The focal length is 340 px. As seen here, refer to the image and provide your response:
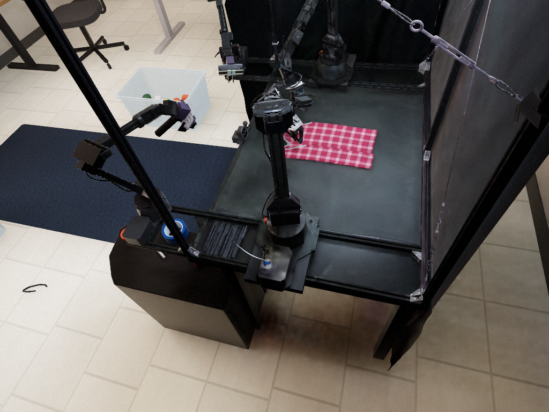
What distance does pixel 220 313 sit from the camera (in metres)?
1.272

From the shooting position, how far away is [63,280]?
2.026 metres

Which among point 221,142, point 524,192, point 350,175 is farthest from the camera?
point 221,142

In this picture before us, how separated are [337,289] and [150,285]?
739 mm

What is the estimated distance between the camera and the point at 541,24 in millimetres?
531

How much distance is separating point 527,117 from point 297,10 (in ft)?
4.662

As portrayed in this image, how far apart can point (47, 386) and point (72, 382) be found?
12.1 cm

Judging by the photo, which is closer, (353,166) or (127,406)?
(353,166)

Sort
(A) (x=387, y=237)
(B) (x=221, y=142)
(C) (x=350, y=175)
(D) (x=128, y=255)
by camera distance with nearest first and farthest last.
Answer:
(A) (x=387, y=237) < (C) (x=350, y=175) < (D) (x=128, y=255) < (B) (x=221, y=142)

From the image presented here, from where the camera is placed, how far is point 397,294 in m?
0.977

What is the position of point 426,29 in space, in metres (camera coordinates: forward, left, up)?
(1.512, -0.681, 0.791)

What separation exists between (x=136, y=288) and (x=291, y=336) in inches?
31.51

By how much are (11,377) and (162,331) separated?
77.7cm

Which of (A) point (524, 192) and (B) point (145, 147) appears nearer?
(A) point (524, 192)

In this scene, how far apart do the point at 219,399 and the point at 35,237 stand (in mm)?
1651

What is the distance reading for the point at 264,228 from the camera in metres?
1.134

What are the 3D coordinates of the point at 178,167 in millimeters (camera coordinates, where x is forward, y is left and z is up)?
(2498, 712, 288)

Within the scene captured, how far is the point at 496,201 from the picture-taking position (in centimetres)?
59.9

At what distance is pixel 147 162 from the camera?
8.415 ft

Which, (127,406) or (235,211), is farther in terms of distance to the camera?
(127,406)

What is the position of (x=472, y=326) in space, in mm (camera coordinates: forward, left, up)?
(1630, -954, -584)

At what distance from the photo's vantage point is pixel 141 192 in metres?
1.142

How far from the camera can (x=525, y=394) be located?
144.6cm
